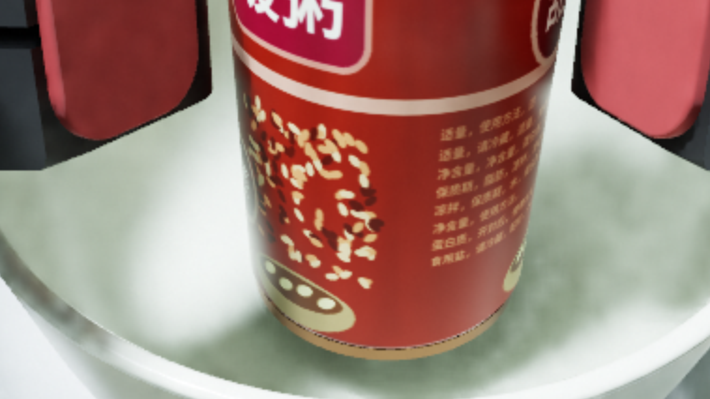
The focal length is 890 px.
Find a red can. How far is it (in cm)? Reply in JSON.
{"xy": [459, 53], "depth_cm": 13.5}
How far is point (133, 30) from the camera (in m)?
0.129
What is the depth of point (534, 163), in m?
0.167
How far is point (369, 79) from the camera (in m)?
0.136
